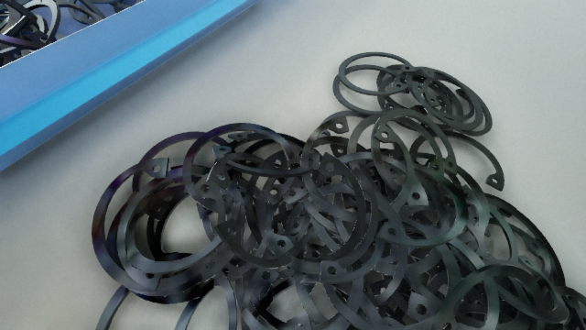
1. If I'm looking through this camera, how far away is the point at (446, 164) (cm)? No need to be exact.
9
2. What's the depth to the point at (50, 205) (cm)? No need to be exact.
8
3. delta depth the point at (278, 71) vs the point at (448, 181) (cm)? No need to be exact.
4
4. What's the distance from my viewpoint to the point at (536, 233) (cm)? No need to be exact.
9
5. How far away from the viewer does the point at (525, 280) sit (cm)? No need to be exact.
6
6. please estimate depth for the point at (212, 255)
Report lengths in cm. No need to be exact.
7
